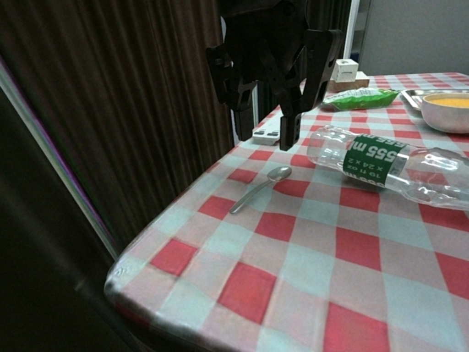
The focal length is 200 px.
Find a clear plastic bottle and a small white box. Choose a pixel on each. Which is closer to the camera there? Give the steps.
Clear plastic bottle: pixel (388, 166), depth: about 22.8 cm
Small white box: pixel (343, 70), depth: about 67.5 cm
Depths: 22.8 < 67.5
Answer: clear plastic bottle
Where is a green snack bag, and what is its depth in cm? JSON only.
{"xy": [348, 101], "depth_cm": 53.0}
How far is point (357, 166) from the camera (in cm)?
25.3
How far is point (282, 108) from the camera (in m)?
0.193
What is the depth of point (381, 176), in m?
0.236
